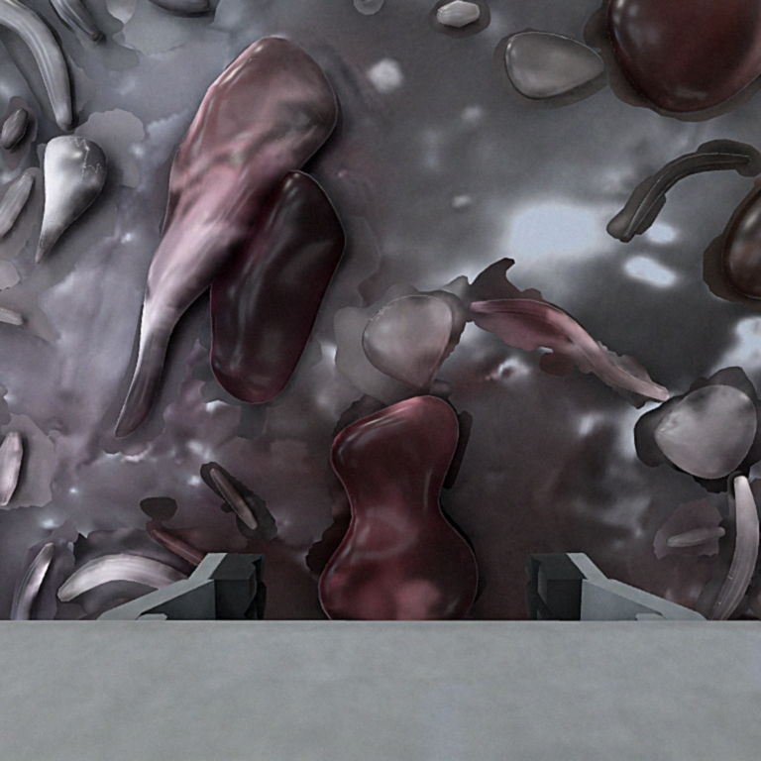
In the wrist camera view, aligning the jaws with the dark red organ near (x=404, y=456) takes a move of 4 millimetres right and 27 millimetres up.
The horizontal offset in the image from the tool tip to the long pink trimming near (x=215, y=176) is 53 millimetres left.
The fish scrap shred near (x=36, y=602) is at a depth of 180 millimetres.
To face the long pink trimming near (x=215, y=176) head-on, the arm should shift in its camera frame up.
To point right at the fish scrap shred near (x=36, y=602), I need to shift 125 millimetres left and 28 millimetres down.
